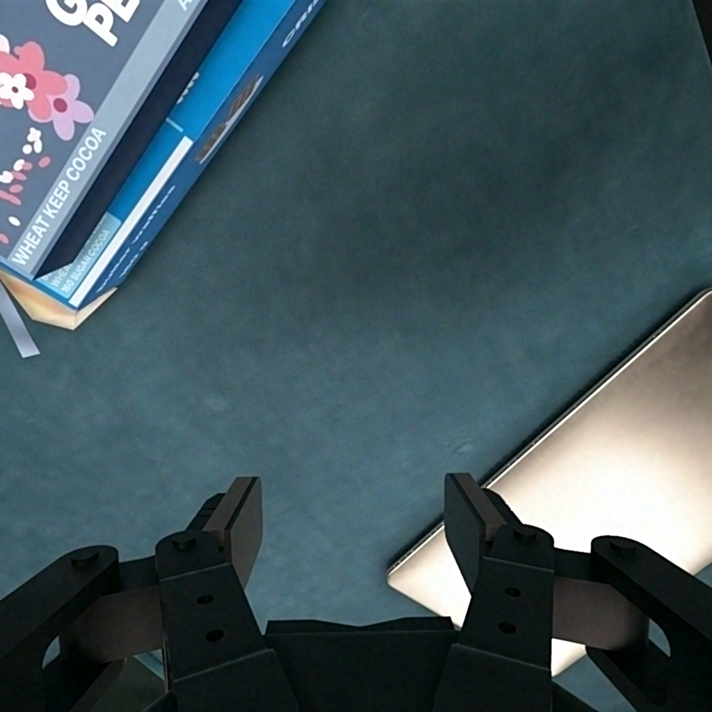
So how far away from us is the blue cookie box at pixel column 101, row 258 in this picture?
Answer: approx. 21.2 cm
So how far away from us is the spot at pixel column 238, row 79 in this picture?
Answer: approx. 19.0 cm
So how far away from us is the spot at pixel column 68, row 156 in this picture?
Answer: approx. 16.6 cm
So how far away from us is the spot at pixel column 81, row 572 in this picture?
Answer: approx. 9.2 cm
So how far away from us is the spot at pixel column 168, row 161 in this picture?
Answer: approx. 19.9 cm
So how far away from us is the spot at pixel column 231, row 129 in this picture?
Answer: approx. 24.5 cm
